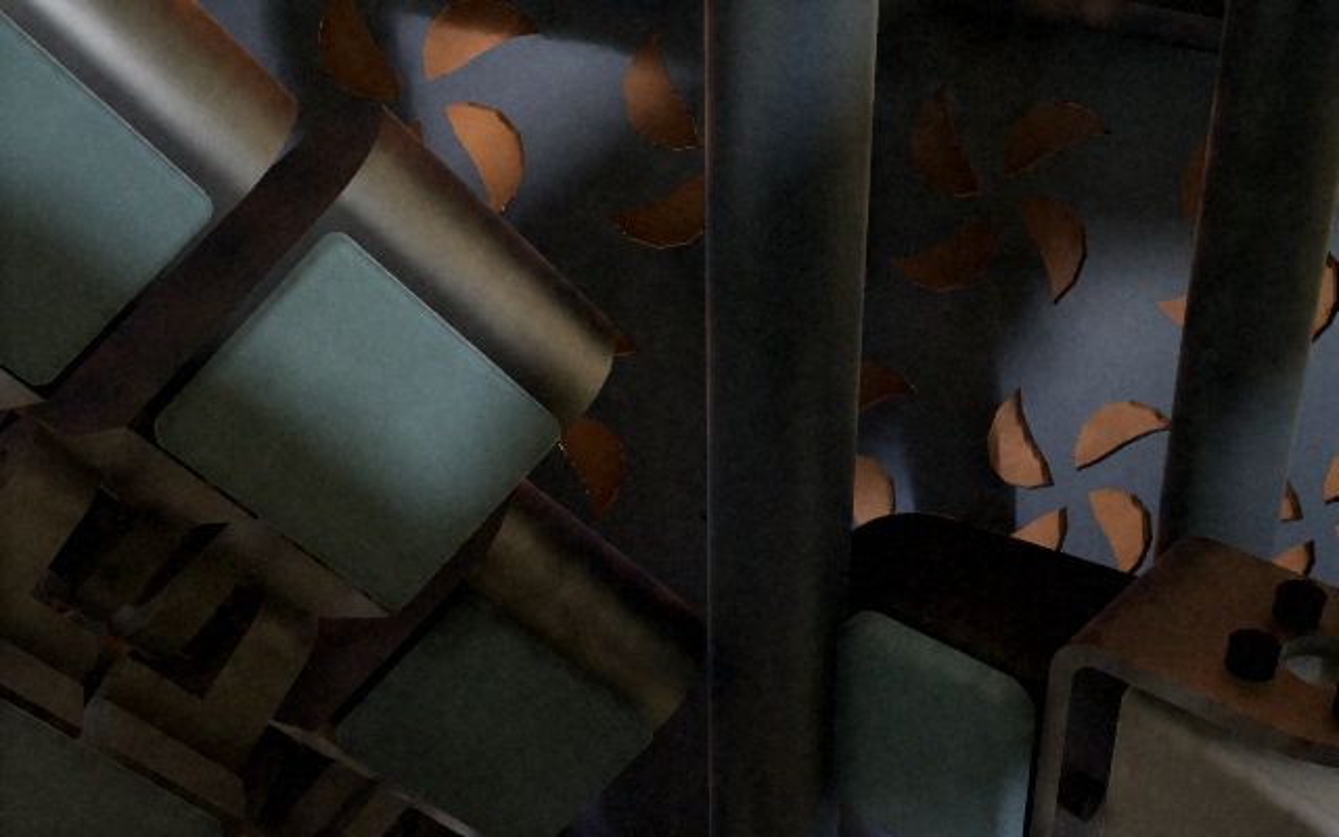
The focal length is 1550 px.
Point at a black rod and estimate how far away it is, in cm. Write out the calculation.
Location: (779, 649)
Opposite edges: (707, 418), (857, 418)
Apparent span = 857 - 707 = 150 px
Physical span ≈ 1.2 cm
Distance from the camera = focal length · physical span / apparent span = 1550 · 1.2 / 150 = 12.4 cm
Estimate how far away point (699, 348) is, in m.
0.194
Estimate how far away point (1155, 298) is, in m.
0.200
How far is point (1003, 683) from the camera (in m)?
0.125
